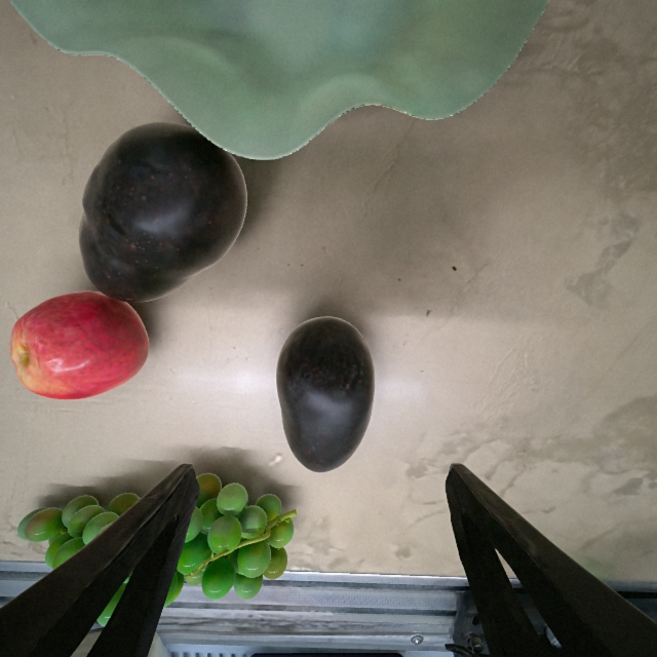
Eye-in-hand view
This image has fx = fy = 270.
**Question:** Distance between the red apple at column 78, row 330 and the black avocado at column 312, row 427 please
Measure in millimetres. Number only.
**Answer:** 120

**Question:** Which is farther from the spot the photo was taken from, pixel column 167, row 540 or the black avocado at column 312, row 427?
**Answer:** black avocado at column 312, row 427

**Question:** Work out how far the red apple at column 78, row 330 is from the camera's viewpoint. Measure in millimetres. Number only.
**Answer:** 128

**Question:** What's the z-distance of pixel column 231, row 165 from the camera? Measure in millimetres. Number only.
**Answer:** 115

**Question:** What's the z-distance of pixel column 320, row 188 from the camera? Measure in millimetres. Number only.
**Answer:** 156

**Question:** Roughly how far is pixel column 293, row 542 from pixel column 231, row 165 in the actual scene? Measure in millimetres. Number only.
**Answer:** 265

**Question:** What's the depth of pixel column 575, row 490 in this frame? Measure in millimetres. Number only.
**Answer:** 212

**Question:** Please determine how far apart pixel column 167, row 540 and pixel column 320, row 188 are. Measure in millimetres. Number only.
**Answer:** 167

